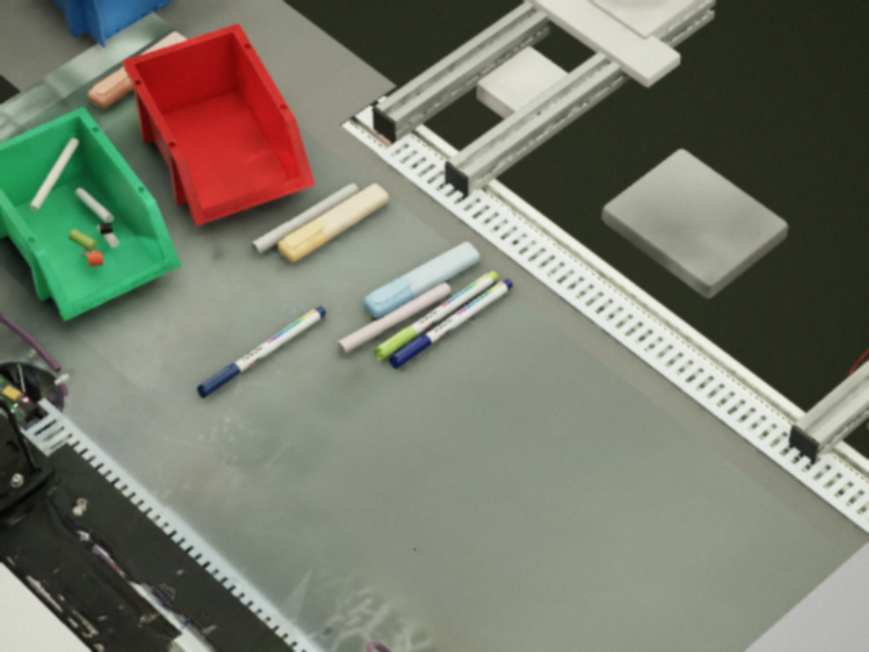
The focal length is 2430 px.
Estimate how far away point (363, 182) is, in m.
2.312
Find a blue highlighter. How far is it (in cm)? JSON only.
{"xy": [463, 253], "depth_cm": 223.7}
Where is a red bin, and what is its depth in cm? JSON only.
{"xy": [227, 97], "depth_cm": 238.0}
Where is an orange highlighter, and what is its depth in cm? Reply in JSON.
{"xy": [353, 205], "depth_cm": 227.4}
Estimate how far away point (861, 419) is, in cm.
212.3
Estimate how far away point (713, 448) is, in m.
2.113
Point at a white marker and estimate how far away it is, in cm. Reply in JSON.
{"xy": [477, 303], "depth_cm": 220.3}
